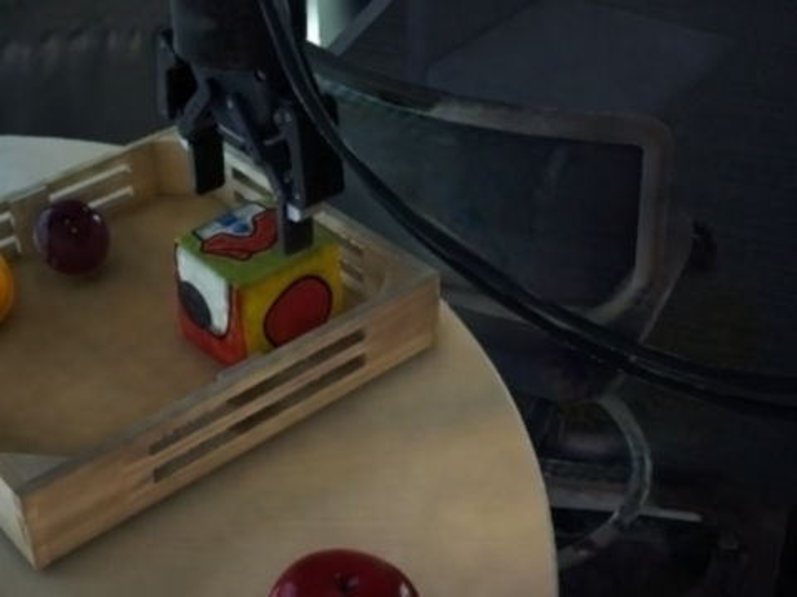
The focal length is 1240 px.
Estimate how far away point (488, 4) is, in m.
2.58
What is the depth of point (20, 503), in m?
0.64
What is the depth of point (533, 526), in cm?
67.6
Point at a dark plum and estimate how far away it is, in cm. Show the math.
Pixel: (62, 224)
Edges: (44, 210), (101, 266)
Size in the image = √((101 − 44)² + (266 − 210)²) = 80 px
Physical size ≈ 5.5 cm
Distance from the camera = focal length × physical size / size in the image = 1240 × 5.5 / 80 = 85.2 cm
